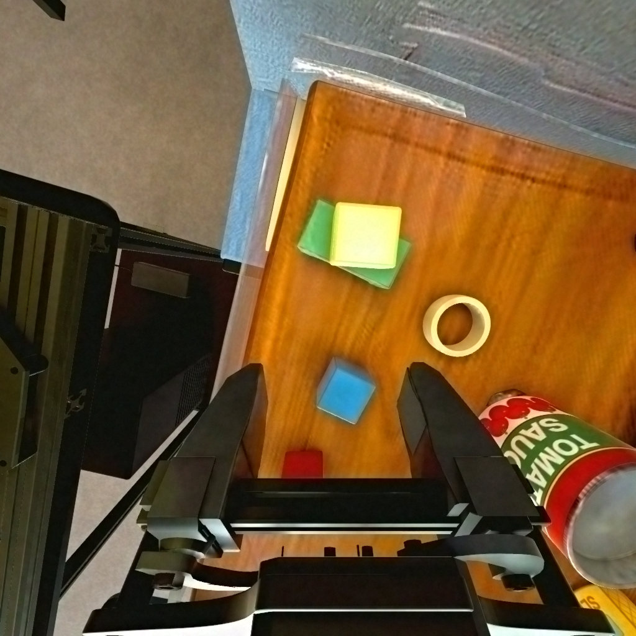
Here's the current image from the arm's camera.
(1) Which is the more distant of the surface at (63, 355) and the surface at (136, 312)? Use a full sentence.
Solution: As for the surface at (63, 355) and the surface at (136, 312), the farther away is the surface at (136, 312).
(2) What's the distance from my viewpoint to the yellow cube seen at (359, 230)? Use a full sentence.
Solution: The distance between the lens and the yellow cube seen at (359, 230) is 12.8 cm.
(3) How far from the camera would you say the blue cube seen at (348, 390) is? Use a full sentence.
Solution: Relative to the camera, the blue cube seen at (348, 390) sits at a depth of 17.3 cm.
